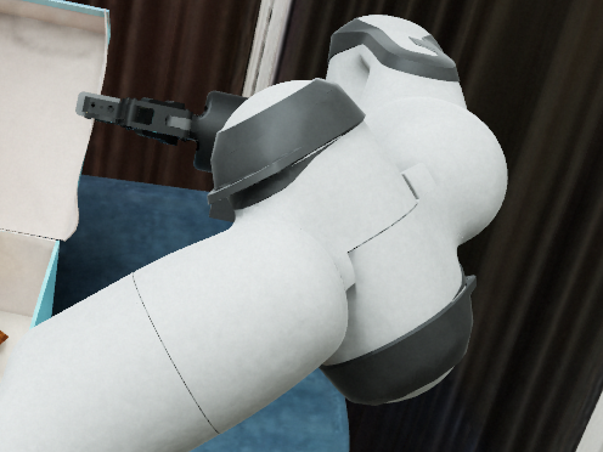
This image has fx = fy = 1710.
Give me the depth of the spot at (403, 135).
1.14m

Give the depth of the spot at (187, 213) relative to the camera.
1.84m

Along the viewing direction, how far away is the spot at (460, 159)?
1.13m

